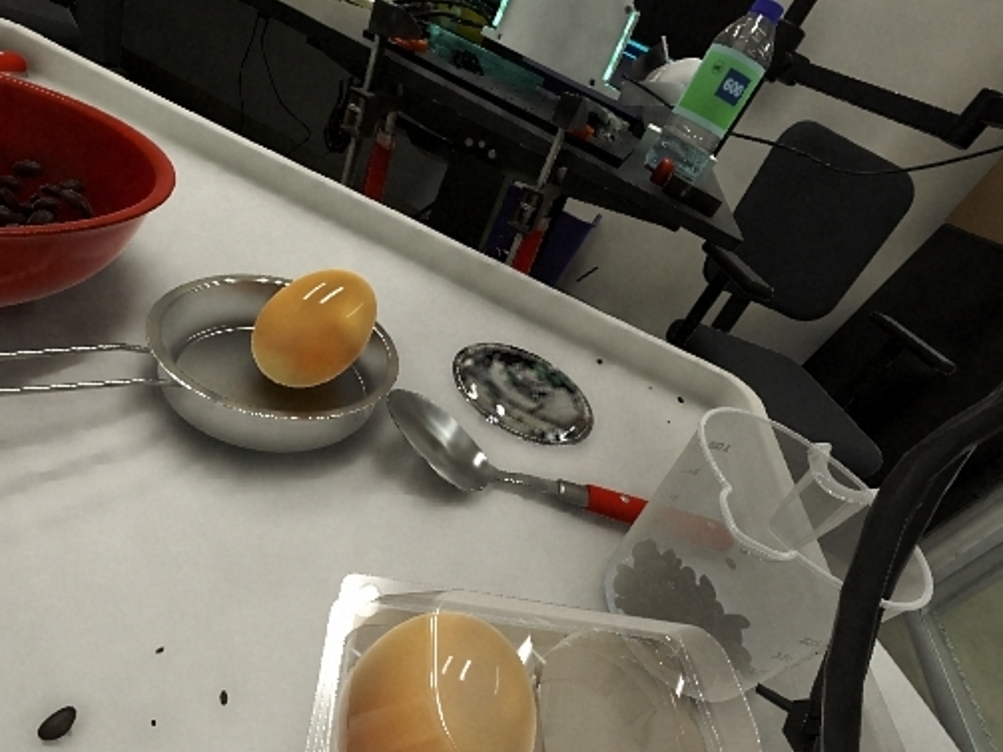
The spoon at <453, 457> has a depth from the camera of 24 cm.
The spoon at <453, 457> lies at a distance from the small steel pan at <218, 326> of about 13 cm.
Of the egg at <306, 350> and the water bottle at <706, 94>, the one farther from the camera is the water bottle.
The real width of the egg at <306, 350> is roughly 6 cm.
